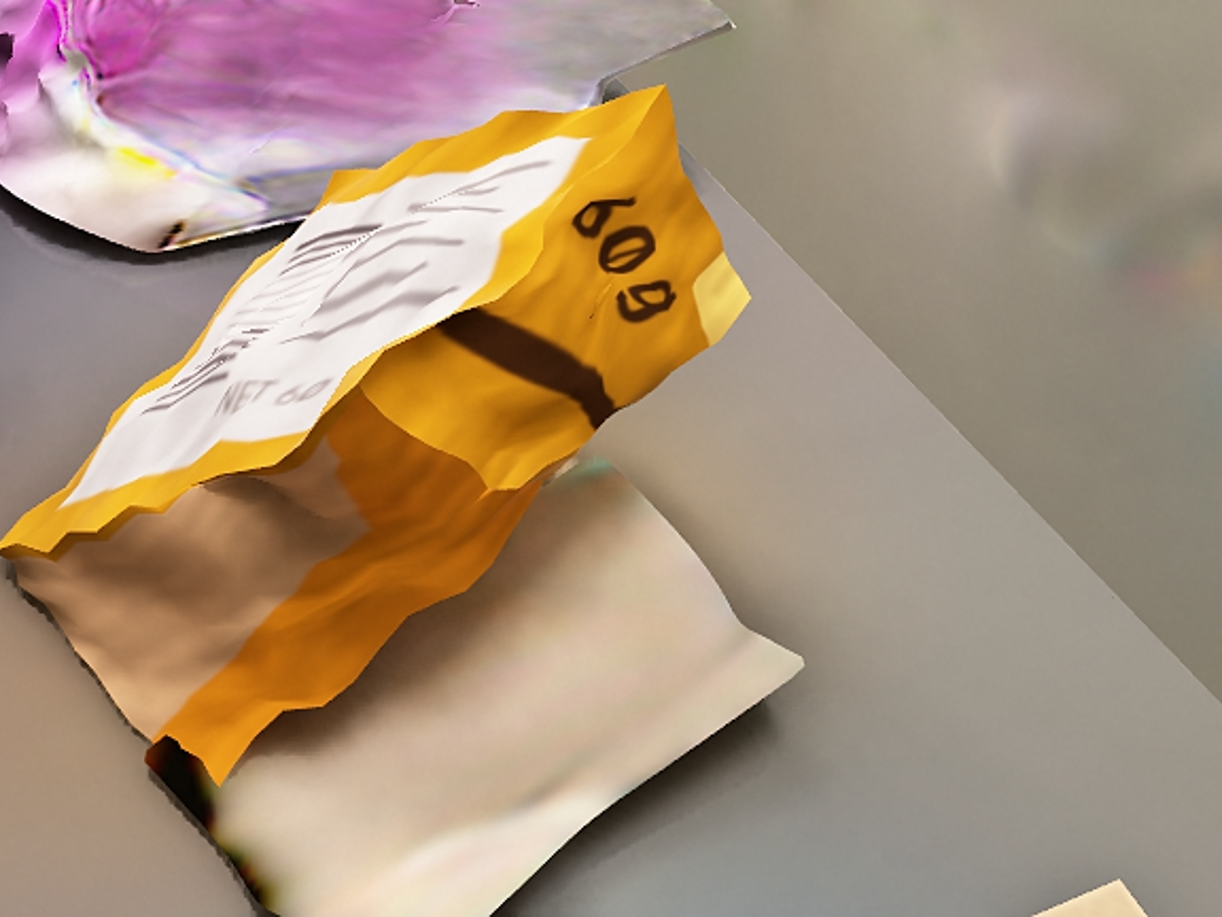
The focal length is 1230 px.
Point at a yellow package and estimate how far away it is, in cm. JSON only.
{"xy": [459, 395], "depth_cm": 18.4}
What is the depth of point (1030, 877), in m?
0.201
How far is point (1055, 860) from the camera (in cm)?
20.4
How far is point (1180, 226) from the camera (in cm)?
59.2
